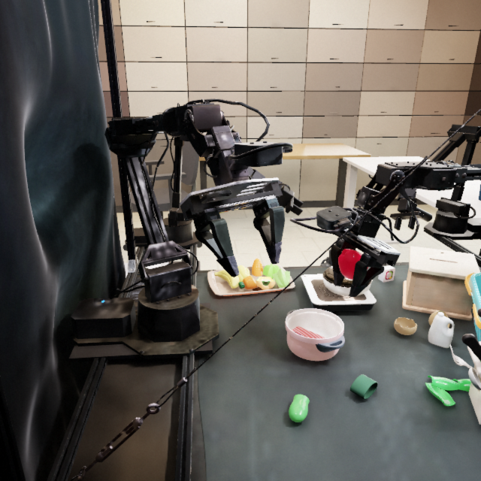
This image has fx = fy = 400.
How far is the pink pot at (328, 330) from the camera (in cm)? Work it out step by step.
True span: about 10.8 cm
Edge pixels: (287, 334), (343, 334)
Span in pixels = 343 - 287 = 56 px
Distance from the camera = focal length * true span / span in pixels = 400 * 10.8 / 56 = 77.1 cm
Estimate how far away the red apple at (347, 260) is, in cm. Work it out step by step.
True span: about 5.0 cm
Edge pixels: (343, 274), (352, 249)
Span in pixels = sqrt((352 - 343)^2 + (274 - 249)^2) = 27 px
Distance from the camera = focal length * true span / span in pixels = 400 * 5.0 / 27 = 74.1 cm
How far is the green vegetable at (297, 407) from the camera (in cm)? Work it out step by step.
True span: about 2.8 cm
Edge pixels: (290, 406), (308, 410)
Span in pixels = sqrt((308 - 290)^2 + (410 - 406)^2) = 18 px
Distance from the camera = focal length * true span / span in pixels = 400 * 2.8 / 18 = 62.2 cm
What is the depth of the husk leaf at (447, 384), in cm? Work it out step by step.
True span: about 4.6 cm
Edge pixels: (432, 380), (459, 387)
Span in pixels = sqrt((459 - 432)^2 + (387 - 380)^2) = 28 px
Distance from the camera = focal length * true span / span in pixels = 400 * 4.6 / 28 = 65.7 cm
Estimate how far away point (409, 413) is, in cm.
65.4
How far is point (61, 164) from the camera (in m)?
0.794
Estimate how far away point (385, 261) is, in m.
0.684
